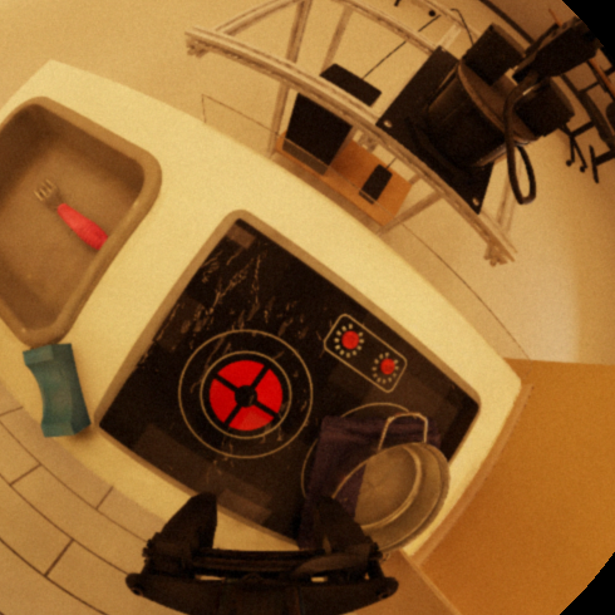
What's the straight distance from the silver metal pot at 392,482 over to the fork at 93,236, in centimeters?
They're about 33.2 cm apart.

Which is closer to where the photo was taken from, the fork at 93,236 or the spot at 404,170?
That's the fork at 93,236.

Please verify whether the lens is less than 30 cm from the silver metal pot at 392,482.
yes

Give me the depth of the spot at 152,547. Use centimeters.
It's roughly 8.0 cm from the lens.

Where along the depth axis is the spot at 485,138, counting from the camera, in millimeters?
196 mm, roughly.

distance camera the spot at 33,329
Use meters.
0.151 m or so.

